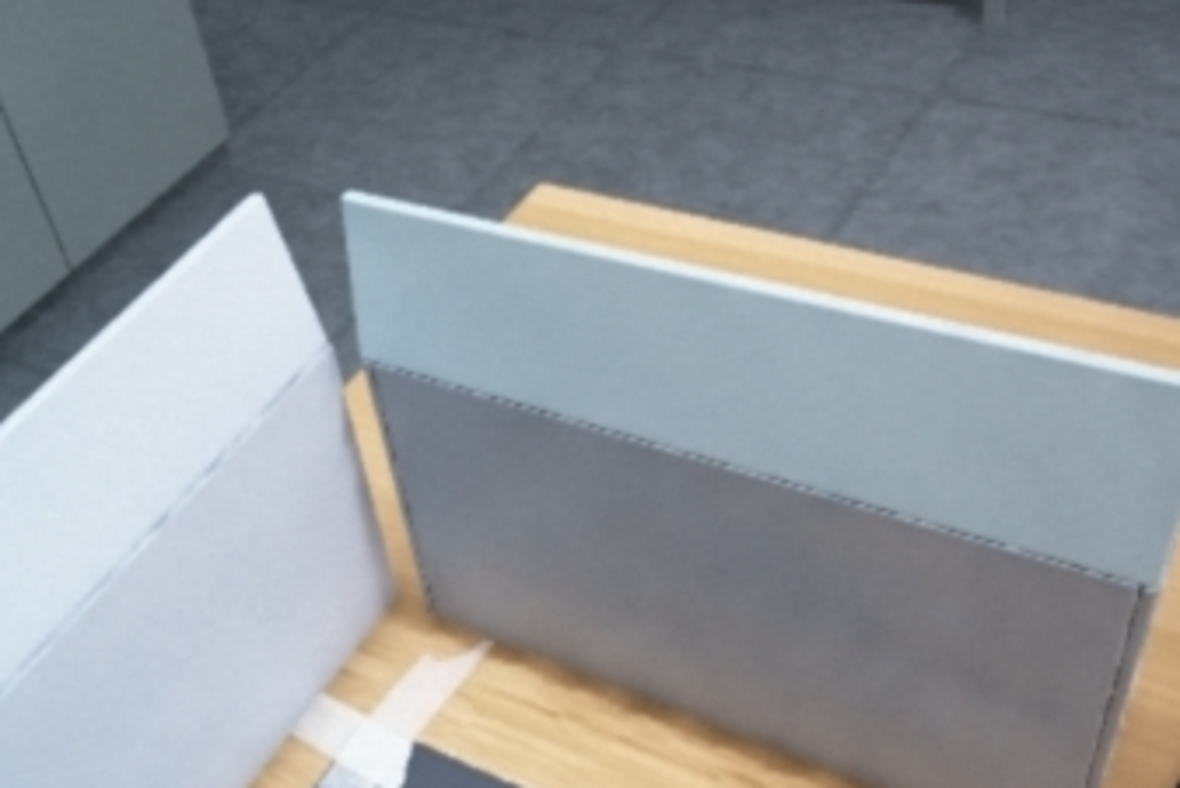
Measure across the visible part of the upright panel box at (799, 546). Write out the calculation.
True size ≈ 35.4 cm
Edges: (385, 454), (1154, 625)
Size in the image = √((1154 − 385)² + (625 − 454)²) = 788 px
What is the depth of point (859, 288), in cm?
94.1
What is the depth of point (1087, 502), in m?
0.50
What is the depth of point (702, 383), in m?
0.57
